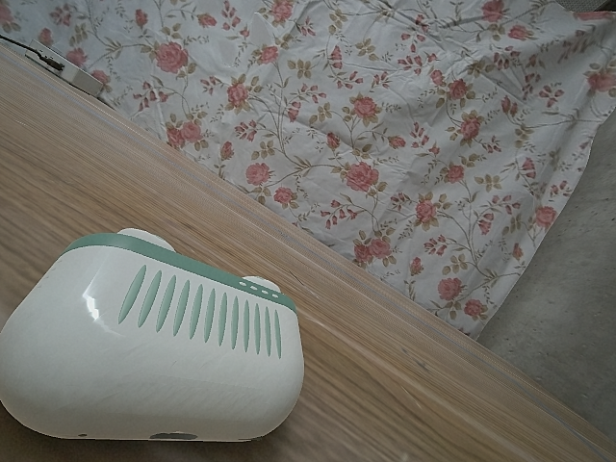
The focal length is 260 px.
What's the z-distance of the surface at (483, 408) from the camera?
18.8 cm
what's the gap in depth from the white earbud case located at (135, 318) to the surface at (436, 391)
12.0 cm
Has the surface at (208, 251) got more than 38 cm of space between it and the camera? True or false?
false
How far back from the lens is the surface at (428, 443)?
10.5 cm
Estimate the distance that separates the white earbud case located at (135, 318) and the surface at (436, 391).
18.7 cm
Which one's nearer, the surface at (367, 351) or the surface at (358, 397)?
the surface at (358, 397)
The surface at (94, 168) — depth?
17.4 cm
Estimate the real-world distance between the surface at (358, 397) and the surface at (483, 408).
14.9 cm
